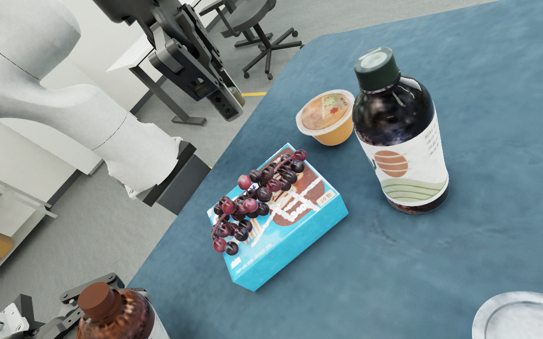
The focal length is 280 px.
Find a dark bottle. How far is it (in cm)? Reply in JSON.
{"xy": [414, 138], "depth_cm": 22.6}
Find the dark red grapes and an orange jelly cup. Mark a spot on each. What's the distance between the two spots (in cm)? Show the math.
Dark red grapes: at (241, 211), depth ≈ 34.8 cm
Orange jelly cup: at (323, 121), depth ≈ 40.3 cm
Difference in the image plane ≈ 16.6 cm
Depth difference = 40.3 − 34.8 = 5.5 cm
Straight-line distance = √(difference in the image plane² + depth difference²) = √(16.6² + 5.5²) = 17.5 cm
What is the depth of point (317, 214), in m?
0.325
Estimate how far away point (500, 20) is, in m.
0.414
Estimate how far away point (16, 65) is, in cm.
45.0
